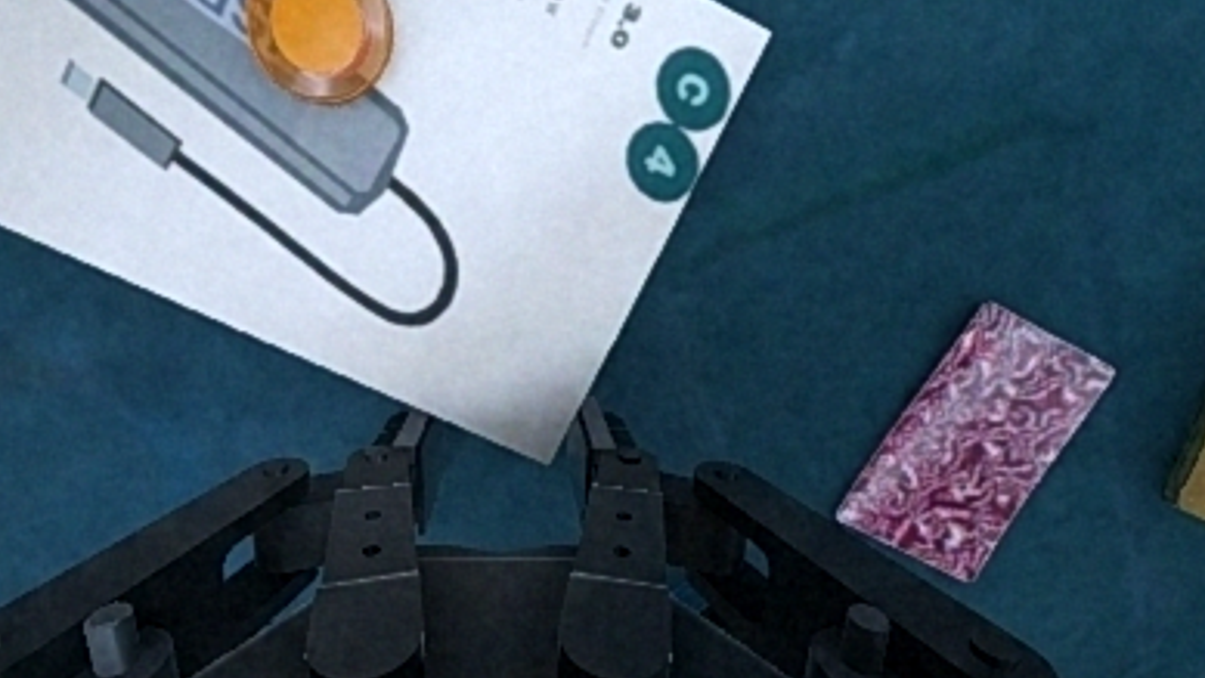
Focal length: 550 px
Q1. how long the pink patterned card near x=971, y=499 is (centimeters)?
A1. 8.8 cm, roughly.

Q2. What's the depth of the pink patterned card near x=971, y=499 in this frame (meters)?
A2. The camera is 0.194 m from the pink patterned card near x=971, y=499.

